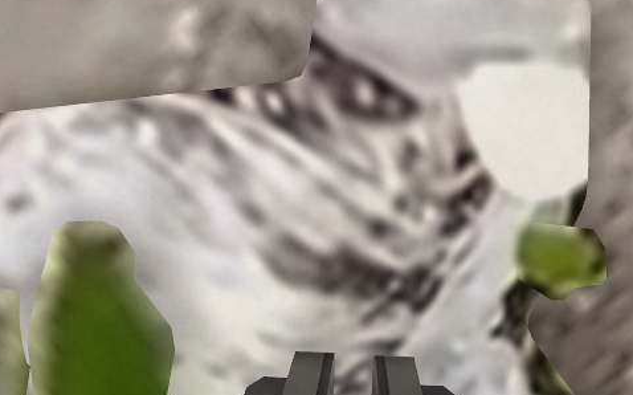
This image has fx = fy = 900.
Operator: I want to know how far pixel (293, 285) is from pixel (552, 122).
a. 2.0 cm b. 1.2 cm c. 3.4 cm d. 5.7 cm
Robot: d.
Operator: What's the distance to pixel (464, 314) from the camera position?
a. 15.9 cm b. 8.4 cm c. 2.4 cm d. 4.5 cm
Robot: a.
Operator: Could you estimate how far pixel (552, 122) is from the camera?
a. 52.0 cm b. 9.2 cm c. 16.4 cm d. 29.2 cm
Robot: c.
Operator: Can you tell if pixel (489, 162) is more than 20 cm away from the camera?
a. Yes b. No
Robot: b.
